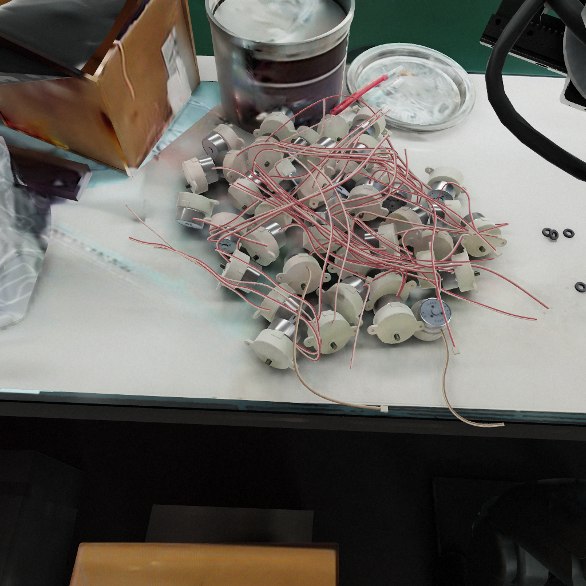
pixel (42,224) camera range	15.7 inches
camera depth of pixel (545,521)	19.0 inches
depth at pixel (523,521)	21.2 inches
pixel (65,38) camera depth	15.1 inches
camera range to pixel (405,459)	40.4 inches
